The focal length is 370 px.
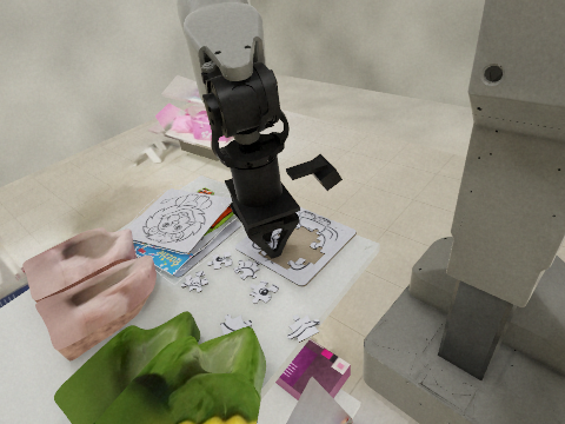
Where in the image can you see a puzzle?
(171,225)

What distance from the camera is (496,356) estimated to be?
3.633ft

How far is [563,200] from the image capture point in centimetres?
65.6

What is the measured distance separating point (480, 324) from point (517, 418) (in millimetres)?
262

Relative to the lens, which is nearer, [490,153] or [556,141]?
[556,141]

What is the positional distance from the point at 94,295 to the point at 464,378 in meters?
1.02

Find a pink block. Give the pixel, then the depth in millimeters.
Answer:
(64, 262), 497 millimeters

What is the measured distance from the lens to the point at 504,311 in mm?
879

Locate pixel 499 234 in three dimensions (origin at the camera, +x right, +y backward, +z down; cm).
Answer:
(42.8, -76.6, 4.5)

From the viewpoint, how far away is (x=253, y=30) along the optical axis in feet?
1.28

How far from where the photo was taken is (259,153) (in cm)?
40.4

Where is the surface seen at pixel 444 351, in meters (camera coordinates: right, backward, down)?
(0.459, -1.095, 0.399)

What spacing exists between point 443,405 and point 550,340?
32.6cm

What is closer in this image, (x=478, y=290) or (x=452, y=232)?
(x=452, y=232)

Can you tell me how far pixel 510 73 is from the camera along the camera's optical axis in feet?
1.81

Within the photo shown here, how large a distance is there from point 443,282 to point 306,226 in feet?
2.59

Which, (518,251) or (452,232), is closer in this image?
(518,251)

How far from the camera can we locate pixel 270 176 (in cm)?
41.8

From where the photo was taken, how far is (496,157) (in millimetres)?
690
